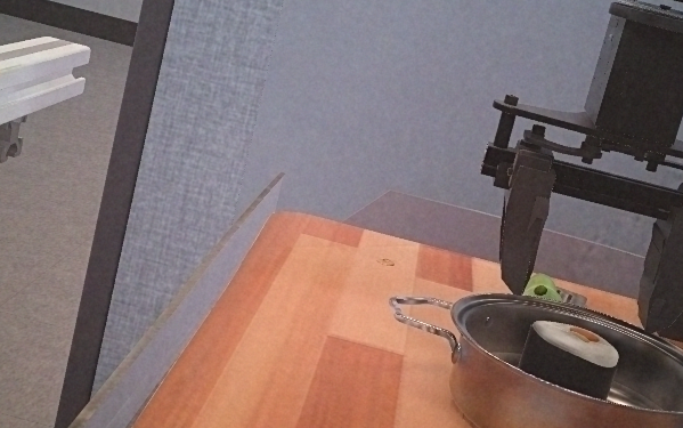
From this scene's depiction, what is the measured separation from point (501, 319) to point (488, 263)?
0.163 m

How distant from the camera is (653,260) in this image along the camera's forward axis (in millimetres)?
409

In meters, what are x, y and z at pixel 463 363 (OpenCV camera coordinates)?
(0.042, 0.052, 0.384)

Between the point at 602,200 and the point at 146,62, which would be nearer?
the point at 602,200

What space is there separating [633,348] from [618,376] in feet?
0.042

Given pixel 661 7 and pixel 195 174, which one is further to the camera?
pixel 195 174

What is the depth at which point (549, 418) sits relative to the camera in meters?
0.356

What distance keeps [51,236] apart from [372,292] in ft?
5.532

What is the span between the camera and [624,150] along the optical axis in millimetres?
397

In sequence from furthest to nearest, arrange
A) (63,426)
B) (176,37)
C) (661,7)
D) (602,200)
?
(63,426) > (176,37) > (602,200) > (661,7)

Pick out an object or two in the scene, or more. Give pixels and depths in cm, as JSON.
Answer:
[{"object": "silver metal pot", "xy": [652, 413], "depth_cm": 34.8}]

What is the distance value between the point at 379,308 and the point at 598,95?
134 millimetres

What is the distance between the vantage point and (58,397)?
147.4 cm

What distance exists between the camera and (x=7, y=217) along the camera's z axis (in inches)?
83.97

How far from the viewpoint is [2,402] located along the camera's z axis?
1426mm

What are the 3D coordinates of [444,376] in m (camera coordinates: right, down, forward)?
(0.039, 0.061, 0.417)

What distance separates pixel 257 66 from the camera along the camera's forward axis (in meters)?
0.681

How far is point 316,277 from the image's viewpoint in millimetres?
495
